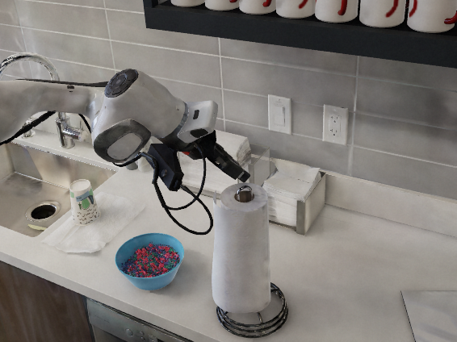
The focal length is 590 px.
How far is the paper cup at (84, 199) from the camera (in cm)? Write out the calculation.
True size ≈ 13.7 cm
Endpoints: (83, 179), (86, 225)
Apparent size = sqrt((86 - 83)^2 + (225 - 179)^2) = 46 px
Depth = focal length * true size / apparent size = 590 * 13.7 / 46 = 175.7 cm
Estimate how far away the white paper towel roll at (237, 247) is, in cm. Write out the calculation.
True size ≈ 12.0 cm
Endpoints: (214, 247), (269, 247)
Apparent size = 269 - 214 = 55 px
Depth = focal length * true size / apparent size = 590 * 12.0 / 55 = 128.7 cm
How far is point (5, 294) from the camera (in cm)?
179.6
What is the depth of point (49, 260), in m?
1.62
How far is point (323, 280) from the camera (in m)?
1.47
